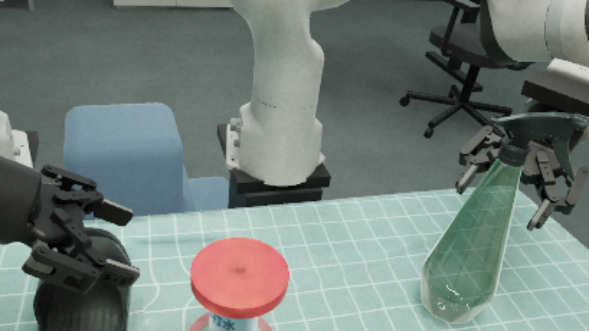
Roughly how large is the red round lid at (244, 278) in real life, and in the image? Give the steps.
Actual size ≈ 9.6 cm
Endpoints: (190, 278), (289, 278)
Size in the image = 289 - 190 = 99 px
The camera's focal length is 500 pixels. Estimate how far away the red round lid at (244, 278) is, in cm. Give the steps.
Distance from the camera = focal length * actual size / size in the image = 500 * 9.6 / 99 = 48.5 cm
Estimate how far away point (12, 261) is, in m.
0.684
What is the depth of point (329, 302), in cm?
68.7
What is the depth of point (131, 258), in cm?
71.3
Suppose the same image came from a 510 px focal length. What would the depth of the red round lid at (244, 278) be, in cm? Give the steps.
Distance from the camera = focal length * actual size / size in the image = 510 * 9.6 / 99 = 49.5 cm
